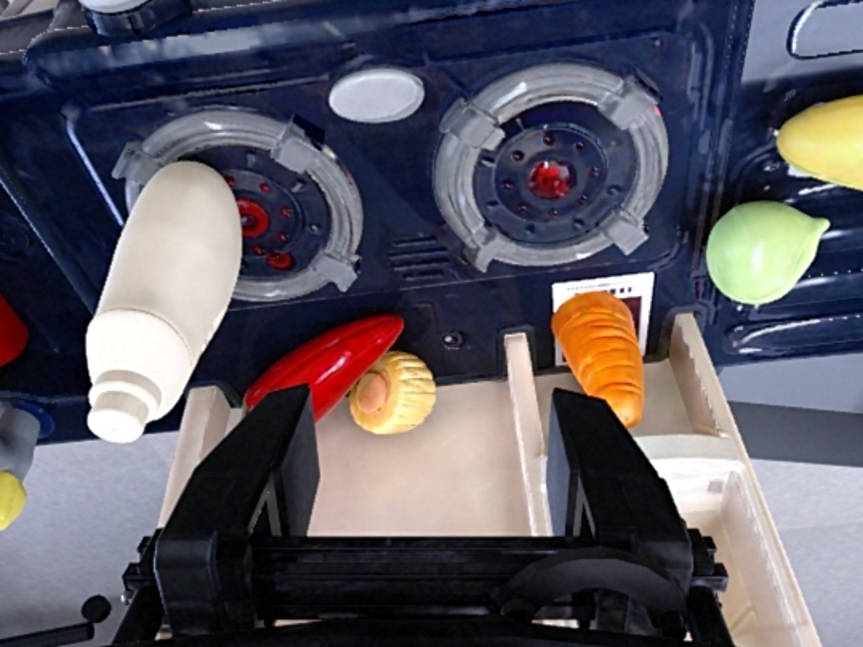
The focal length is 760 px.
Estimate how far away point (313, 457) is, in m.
0.162
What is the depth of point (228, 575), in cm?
11.9
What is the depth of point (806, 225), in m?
0.262
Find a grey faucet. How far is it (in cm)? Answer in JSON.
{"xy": [5, 462], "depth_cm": 32.3}
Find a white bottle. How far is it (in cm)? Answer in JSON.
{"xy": [160, 277], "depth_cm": 20.8}
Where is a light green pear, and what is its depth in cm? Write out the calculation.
Location: (759, 269)
Endpoints: (736, 299), (781, 203)
Apparent span = √((781 - 736)² + (299 - 203)²) = 106 px
Physical span ≈ 3.6 cm
Distance from the camera = focal length × physical span / apparent span = 760 × 3.6 / 106 = 25.8 cm
